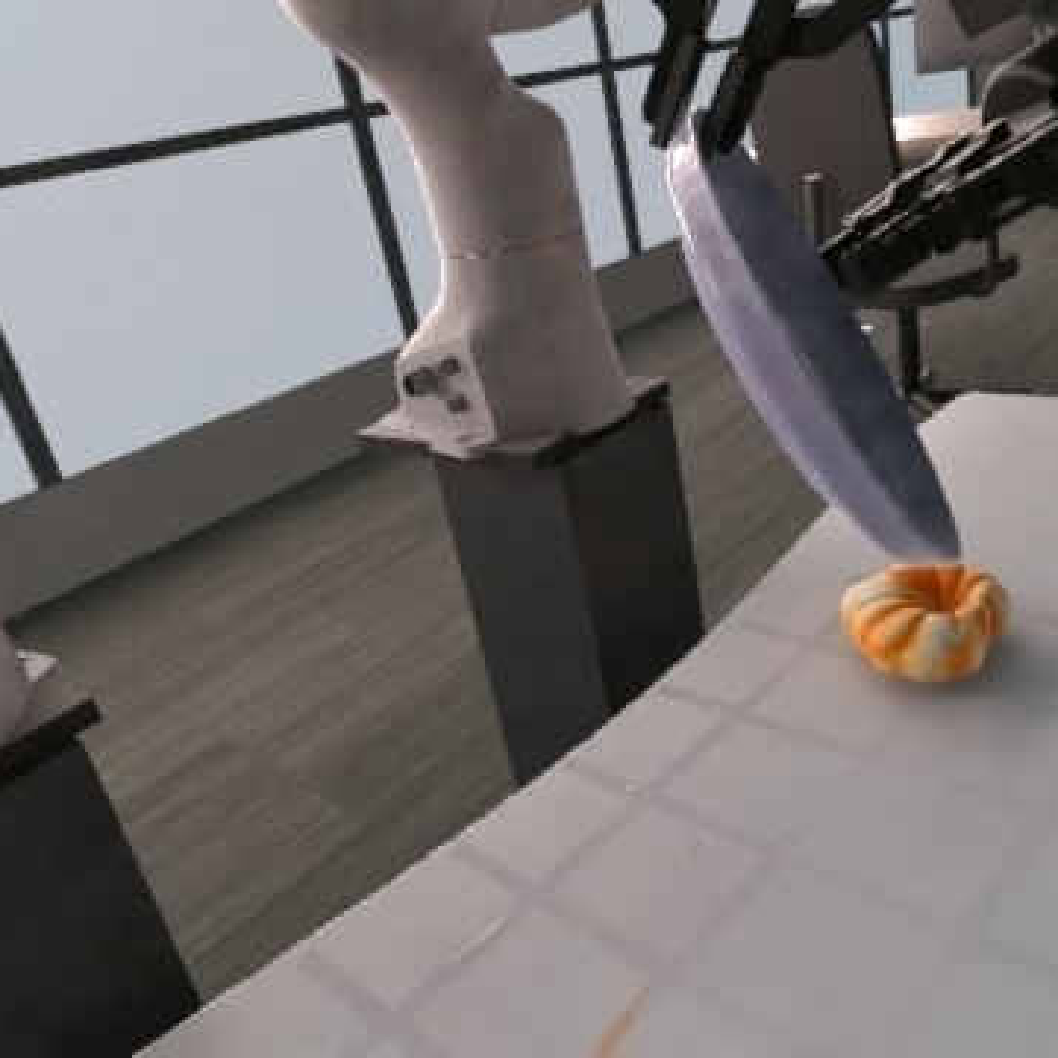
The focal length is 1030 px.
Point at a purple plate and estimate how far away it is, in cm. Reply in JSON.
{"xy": [786, 301], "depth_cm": 45.9}
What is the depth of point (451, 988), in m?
0.468
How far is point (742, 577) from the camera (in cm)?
227.8
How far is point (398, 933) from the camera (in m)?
0.506
